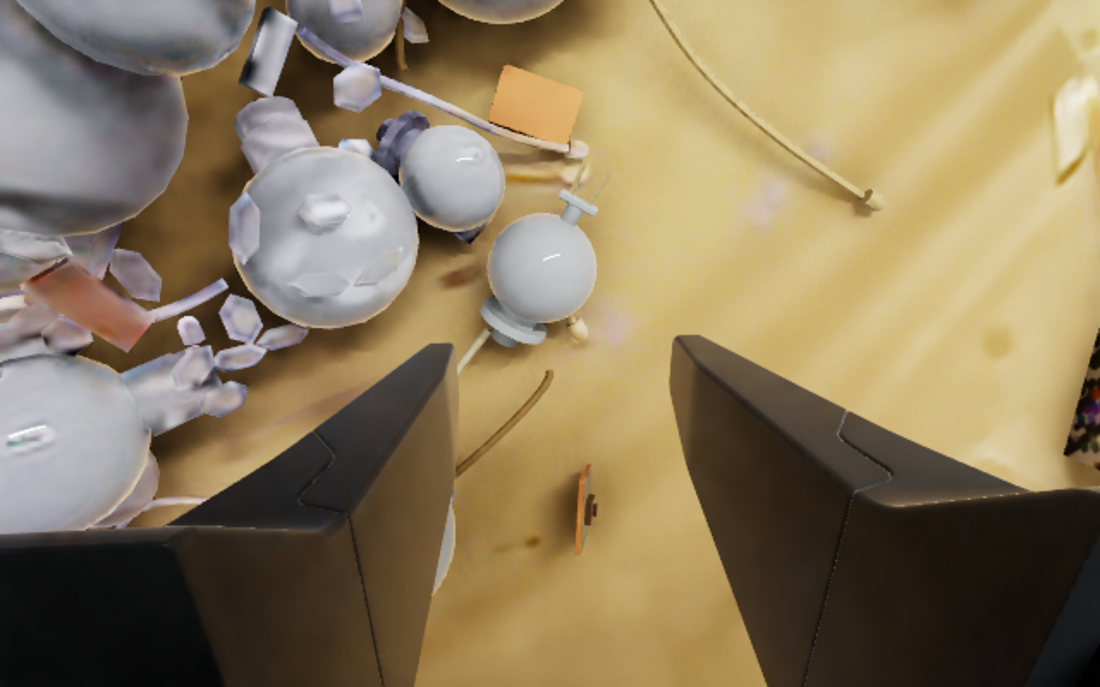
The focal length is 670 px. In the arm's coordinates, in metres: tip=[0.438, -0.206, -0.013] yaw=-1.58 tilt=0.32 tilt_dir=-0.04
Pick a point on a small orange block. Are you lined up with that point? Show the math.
Small orange block: at (526, 103)
Spot straight below the gripper: (547, 322)
Offset right in the image ≈ -0.003 m
Offset up in the image ≈ 0.050 m
Image right, in the arm's axes = (cos(yaw), sin(yaw)) = (cos(-1.58), sin(-1.58)) = (-0.009, -1.000)
Image up, in the arm's axes = (-sin(yaw), cos(yaw)) = (1.000, -0.009)
Move = offset right × image right + offset up × image up = -0.003 × (-0.009, -1.000) + 0.050 × (1.000, -0.009) = (0.050, 0.003) m
Target = tip + move = (0.438, -0.206) + (0.050, 0.003) = (0.488, -0.203) m
Distance to move = √(0.050² + 0.003²) = 0.050 m
Lined up (within 0.02 m)? 0.050 ≥ 0.02, so no
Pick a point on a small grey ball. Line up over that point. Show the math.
Small grey ball: at (538, 263)
Spot straight below the gripper: (547, 322)
Offset right in the image ≈ -0.002 m
Offset up in the image ≈ 0.016 m
Image right, in the arm's axes = (cos(yaw), sin(yaw)) = (cos(-1.58), sin(-1.58)) = (-0.009, -1.000)
Image up, in the arm's axes = (-sin(yaw), cos(yaw)) = (1.000, -0.009)
Move = offset right × image right + offset up × image up = -0.002 × (-0.009, -1.000) + 0.016 × (1.000, -0.009) = (0.016, 0.002) m
Target = tip + move = (0.438, -0.206) + (0.016, 0.002) = (0.454, -0.204) m
Distance to move = √(0.016² + 0.002²) = 0.016 m
Lined up before moving (within 0.02 m)? 0.016 < 0.02, so yes
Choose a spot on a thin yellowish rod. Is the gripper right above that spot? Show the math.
Thin yellowish rod: at (868, 198)
Spot straight below the gripper: (547, 322)
Offset right in the image ≈ 0.077 m
Offset up in the image ≈ 0.028 m
Image right, in the arm's axes = (cos(yaw), sin(yaw)) = (cos(-1.58), sin(-1.58)) = (-0.009, -1.000)
Image up, in the arm's axes = (-sin(yaw), cos(yaw)) = (1.000, -0.009)
Move = offset right × image right + offset up × image up = 0.077 × (-0.009, -1.000) + 0.028 × (1.000, -0.009) = (0.027, -0.077) m
Target = tip + move = (0.438, -0.206) + (0.027, -0.077) = (0.465, -0.283) m
Distance to move = √(0.027² + (-0.077)²) = 0.082 m
Lined up (within 0.02 m)? 0.082 ≥ 0.02, so no
